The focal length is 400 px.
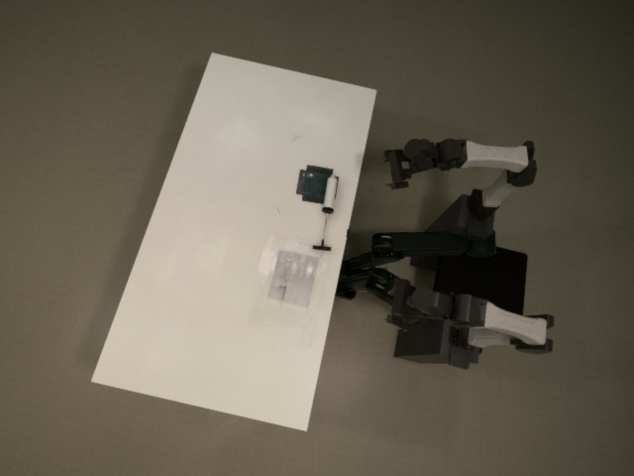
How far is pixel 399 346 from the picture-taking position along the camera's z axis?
201.7cm

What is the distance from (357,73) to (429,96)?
48.3 cm

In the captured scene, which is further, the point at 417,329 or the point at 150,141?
the point at 150,141

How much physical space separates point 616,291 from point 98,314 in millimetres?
2802

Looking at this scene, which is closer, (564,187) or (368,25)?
(564,187)

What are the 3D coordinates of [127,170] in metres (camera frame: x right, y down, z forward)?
(-1.077, -0.385, 2.300)

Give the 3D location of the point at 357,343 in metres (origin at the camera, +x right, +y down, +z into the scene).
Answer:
(0.208, 0.547, 2.098)

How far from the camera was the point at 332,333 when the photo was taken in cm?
210.5

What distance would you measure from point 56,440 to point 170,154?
1.543 meters

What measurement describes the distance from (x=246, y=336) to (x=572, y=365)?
70.74 inches

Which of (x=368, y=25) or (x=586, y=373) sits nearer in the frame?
(x=586, y=373)

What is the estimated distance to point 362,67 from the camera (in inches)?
102.72

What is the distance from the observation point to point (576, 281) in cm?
227.5

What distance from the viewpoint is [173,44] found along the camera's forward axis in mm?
2571

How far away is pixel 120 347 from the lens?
51.94 inches

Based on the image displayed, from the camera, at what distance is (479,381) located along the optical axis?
2082mm

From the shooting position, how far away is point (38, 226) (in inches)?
85.53

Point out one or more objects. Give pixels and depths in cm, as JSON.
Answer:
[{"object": "dark cross-shaped sheet", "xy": [309, 187], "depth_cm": 152.5}, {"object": "clear plastic sheet", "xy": [279, 294], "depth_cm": 140.1}, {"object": "air pump", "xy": [329, 196], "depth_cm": 147.5}]
